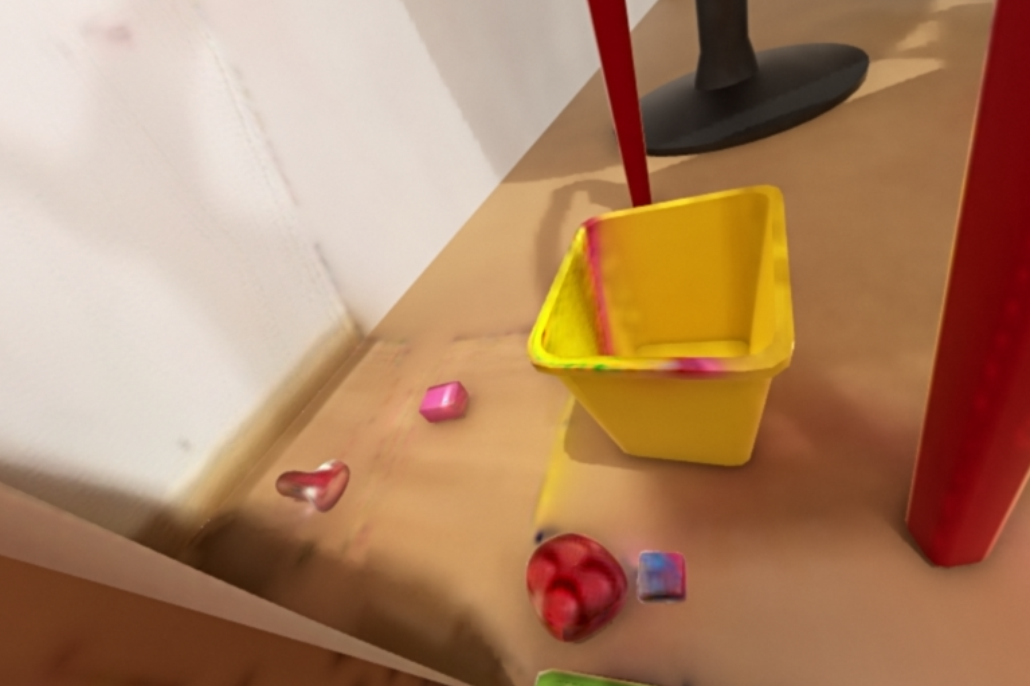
How much jaw opening does the yellow container require?
120 mm
Could you estimate how far the yellow container is from the camera?
335 mm
